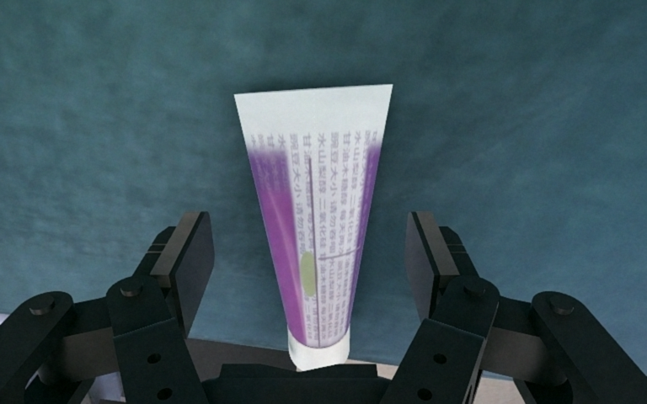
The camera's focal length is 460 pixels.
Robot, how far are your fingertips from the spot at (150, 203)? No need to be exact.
9 centimeters
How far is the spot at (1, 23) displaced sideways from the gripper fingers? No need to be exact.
Left 10 centimeters
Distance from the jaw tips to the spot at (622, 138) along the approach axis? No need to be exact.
4 centimeters
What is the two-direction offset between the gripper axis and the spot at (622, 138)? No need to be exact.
Right 12 centimeters, then up 2 centimeters
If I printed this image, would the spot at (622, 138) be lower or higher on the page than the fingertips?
Higher
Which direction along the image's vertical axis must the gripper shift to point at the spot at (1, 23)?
Up
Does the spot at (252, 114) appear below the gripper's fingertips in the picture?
No
